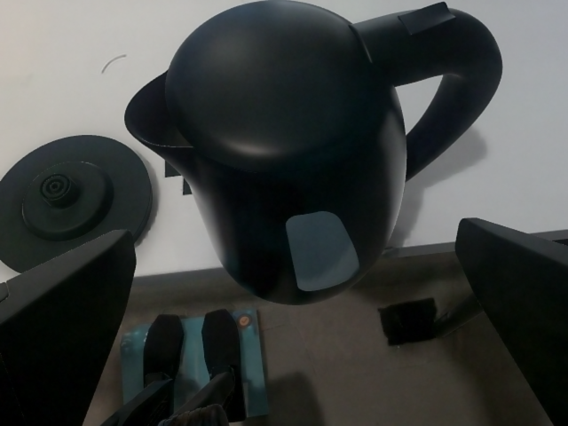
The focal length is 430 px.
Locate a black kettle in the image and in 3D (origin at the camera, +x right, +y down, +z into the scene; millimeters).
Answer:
(289,224), at (3, 6, 229)

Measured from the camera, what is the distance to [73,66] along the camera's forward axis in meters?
0.498

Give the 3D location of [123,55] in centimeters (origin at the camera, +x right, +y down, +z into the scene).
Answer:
(-18.9, -18.6, 50.3)

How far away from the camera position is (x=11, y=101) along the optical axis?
0.476 m

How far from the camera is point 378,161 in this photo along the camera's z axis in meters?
0.221

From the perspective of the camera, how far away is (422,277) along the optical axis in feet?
3.783

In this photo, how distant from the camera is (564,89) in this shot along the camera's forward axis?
0.465 meters

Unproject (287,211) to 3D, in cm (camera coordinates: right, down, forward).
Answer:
(0.2, -0.1, 21.9)

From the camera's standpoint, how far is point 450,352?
106.5 centimetres

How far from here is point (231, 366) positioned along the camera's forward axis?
3.250ft

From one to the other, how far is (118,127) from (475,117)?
0.350 meters

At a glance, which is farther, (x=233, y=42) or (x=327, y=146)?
(x=233, y=42)

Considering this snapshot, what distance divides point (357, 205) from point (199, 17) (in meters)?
0.407

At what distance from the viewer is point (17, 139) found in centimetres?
45.2

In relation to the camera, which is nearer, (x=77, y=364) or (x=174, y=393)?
(x=77, y=364)

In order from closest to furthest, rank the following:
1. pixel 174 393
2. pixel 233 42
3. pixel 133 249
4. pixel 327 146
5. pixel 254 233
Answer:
pixel 133 249, pixel 327 146, pixel 233 42, pixel 254 233, pixel 174 393

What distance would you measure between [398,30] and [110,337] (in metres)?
0.198

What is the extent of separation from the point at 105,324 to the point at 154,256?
30.8 centimetres
